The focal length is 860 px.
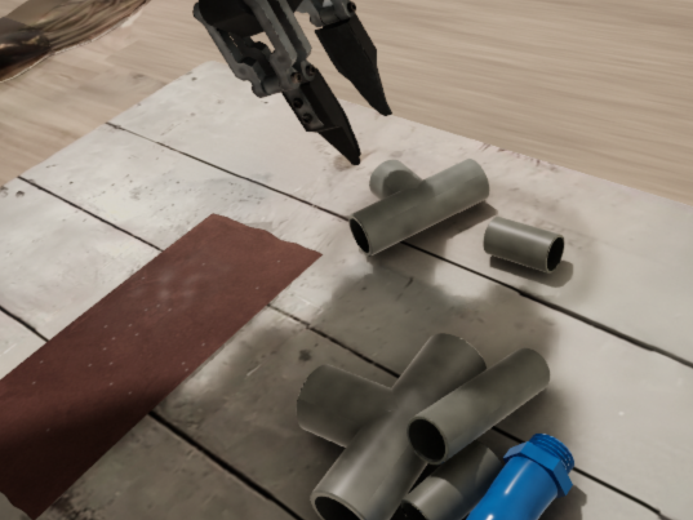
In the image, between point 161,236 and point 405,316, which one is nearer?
point 405,316

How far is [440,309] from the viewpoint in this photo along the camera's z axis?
0.45m

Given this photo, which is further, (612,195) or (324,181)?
(324,181)

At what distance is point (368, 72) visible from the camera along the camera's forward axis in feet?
1.59

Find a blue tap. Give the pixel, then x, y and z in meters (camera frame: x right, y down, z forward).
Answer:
(546, 462), at (0.079, 0.080, 0.338)

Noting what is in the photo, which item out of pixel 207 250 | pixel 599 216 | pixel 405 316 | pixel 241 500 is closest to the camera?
pixel 241 500

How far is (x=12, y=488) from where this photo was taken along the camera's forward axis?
1.355ft

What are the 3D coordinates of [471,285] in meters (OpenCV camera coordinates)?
(0.068, 0.014, 0.462)

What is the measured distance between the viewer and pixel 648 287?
1.434ft

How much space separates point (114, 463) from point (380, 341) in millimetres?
143

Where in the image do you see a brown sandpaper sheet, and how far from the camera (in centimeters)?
[25,463], 42.4 centimeters

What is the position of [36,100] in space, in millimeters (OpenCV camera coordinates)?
(-487, -252, 1362)

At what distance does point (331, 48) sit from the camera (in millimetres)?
480

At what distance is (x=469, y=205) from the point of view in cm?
50.5

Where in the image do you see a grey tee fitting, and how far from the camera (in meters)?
(386,227), 0.483 meters

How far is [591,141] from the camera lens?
1.00m

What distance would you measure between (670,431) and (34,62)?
1356mm

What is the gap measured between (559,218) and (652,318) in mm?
93

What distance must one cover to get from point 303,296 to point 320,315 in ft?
0.07

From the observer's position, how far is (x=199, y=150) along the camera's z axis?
2.057 ft
